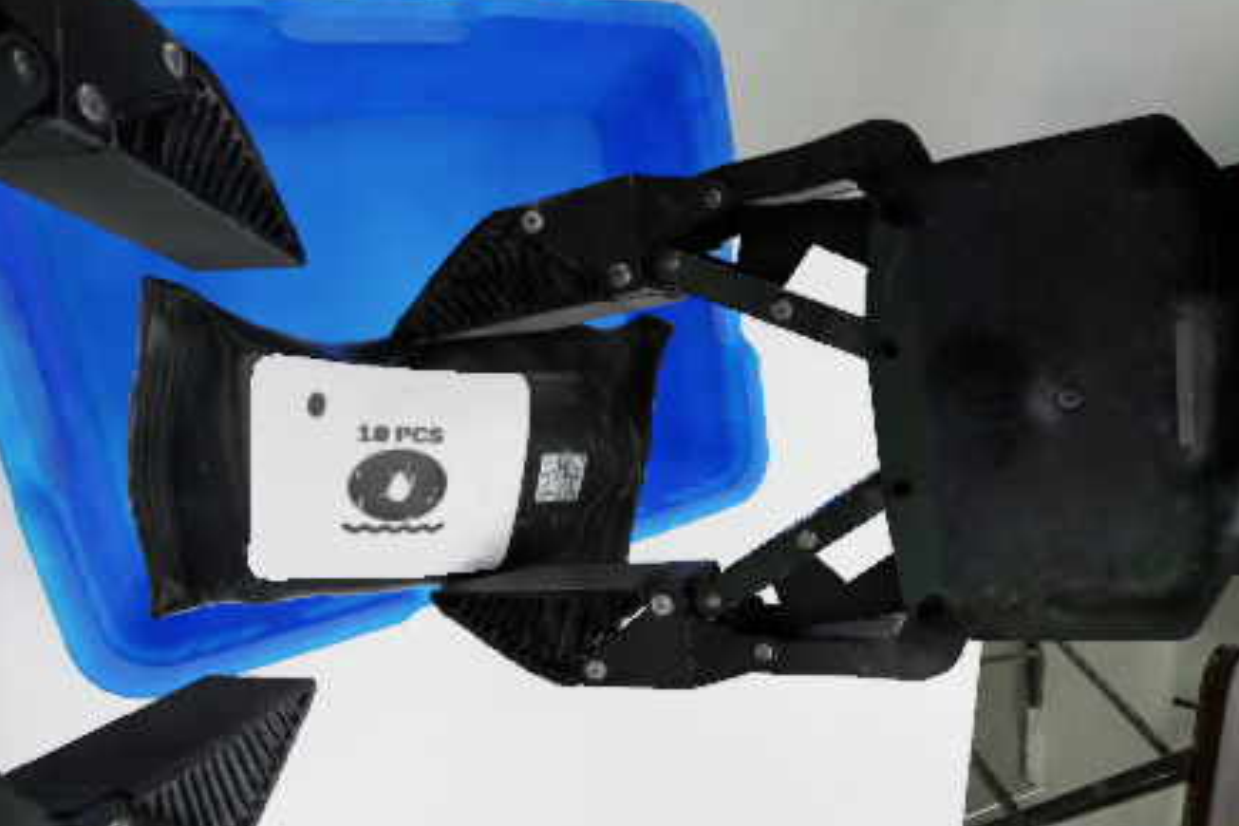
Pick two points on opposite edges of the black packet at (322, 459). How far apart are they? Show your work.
True size ≈ 12.9 cm
Edges: (128, 444), (643, 484)
Size in the image = √((643 − 128)² + (484 − 444)²) = 517 px
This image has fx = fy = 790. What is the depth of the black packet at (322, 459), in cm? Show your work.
Distance = focal length × true size ÷ size in the image = 790 × 12.9 ÷ 517 = 19.7 cm
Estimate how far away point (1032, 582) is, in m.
0.13
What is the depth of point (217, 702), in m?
0.16
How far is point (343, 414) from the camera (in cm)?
17.5
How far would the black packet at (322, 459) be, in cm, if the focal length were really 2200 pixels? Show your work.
Distance = focal length × true size ÷ size in the image = 2200 × 12.9 ÷ 517 = 54.9 cm
